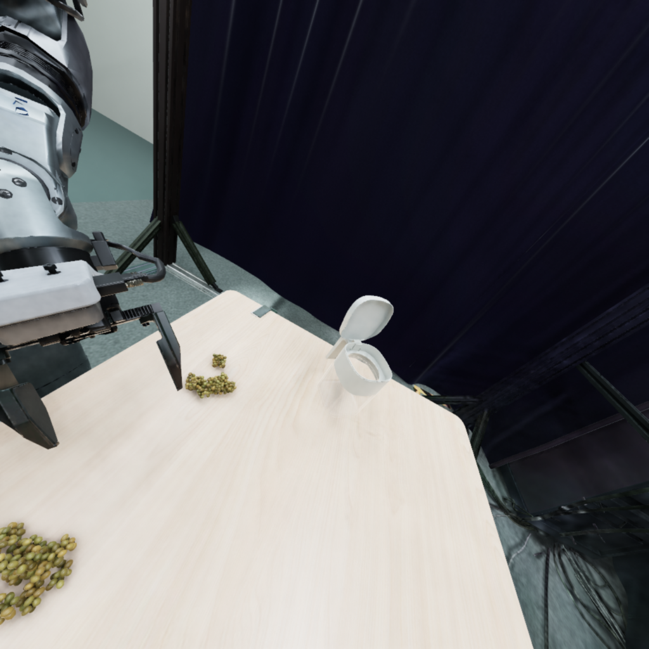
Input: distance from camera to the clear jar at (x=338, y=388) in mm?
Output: 332 mm
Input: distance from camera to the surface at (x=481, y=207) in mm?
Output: 1118 mm
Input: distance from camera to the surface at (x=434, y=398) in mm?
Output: 1323 mm
